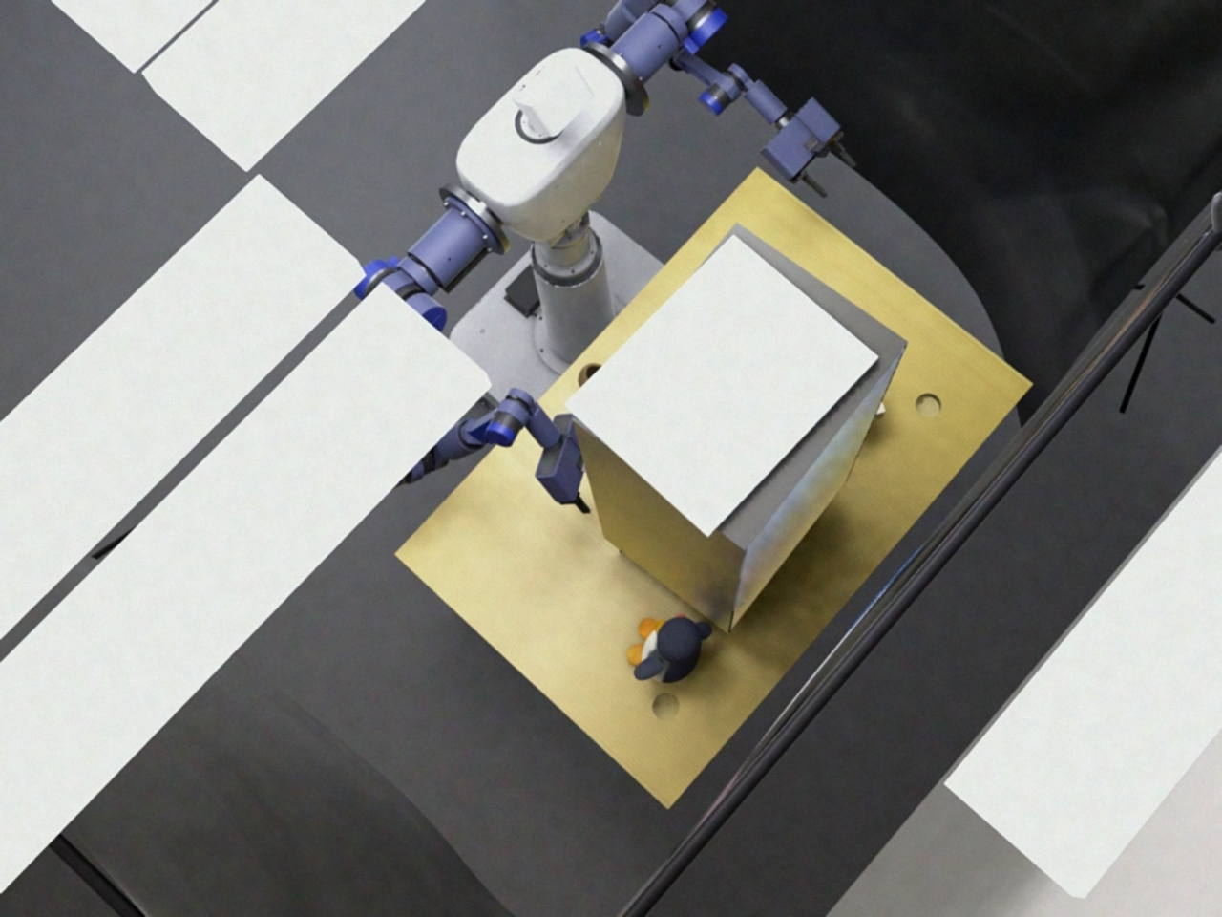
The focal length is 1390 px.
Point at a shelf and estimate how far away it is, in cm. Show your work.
Position in the image: (727, 417)
Edges: (635, 471), (804, 295)
Span in pixels = sqrt((804 - 635)^2 + (471 - 295)^2) = 244 px
Real span: about 36.6 cm
Distance = focal length * real span / span in pixels = 1390 * 36.6 / 244 = 208.5 cm
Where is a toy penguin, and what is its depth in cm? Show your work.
Position in the image: (684, 635)
Edges: (654, 679), (681, 614)
Span in pixels = sqrt((681 - 654)^2 + (679 - 614)^2) = 70 px
Real span: about 14.1 cm
Distance = focal length * real span / span in pixels = 1390 * 14.1 / 70 = 280.0 cm
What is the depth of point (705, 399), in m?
2.030
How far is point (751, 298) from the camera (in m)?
2.068
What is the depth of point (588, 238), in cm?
302.9
